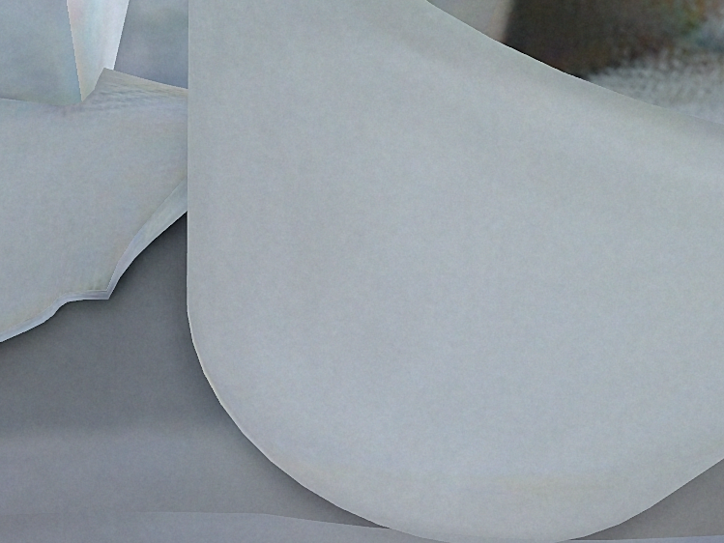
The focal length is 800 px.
**So how far is the point at <228, 167> from the point at <86, 85>, in cm?**
6.5 cm

**Can you tell me which is farther away, the point at <477, 423> or the point at <668, 84>?**
the point at <668, 84>

**Range to the point at <228, 167>, in cm?**
8.3 cm

**What's the depth of the point at <86, 85> in this frame, in cm?**
13.5 cm

**closest to cam between the point at <493, 504> and the point at <349, 230>?**
the point at <349, 230>

**The point at <477, 423> to the point at <495, 342>, how far, in cm?**
1.7 cm

